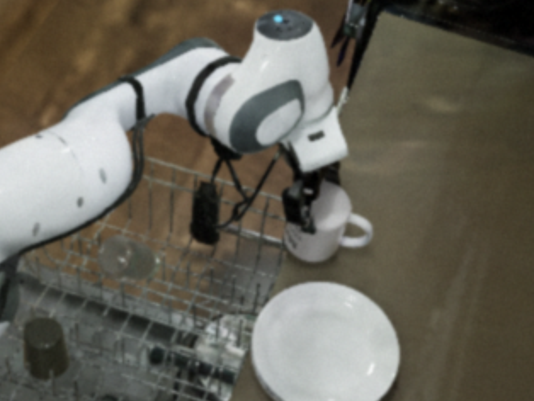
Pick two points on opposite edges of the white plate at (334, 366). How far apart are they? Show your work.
Real size ~ 20.3 cm
Edge pixels: (251, 349), (399, 349)
Size in pixels = 399 - 251 = 148 px
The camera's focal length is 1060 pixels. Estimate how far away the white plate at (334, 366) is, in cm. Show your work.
Distance = focal length * real size / size in pixels = 1060 * 20.3 / 148 = 145.4 cm
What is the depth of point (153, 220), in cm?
268.6
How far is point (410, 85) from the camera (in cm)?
181.9
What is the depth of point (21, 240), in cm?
105.5
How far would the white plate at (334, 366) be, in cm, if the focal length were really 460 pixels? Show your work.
Distance = focal length * real size / size in pixels = 460 * 20.3 / 148 = 63.1 cm
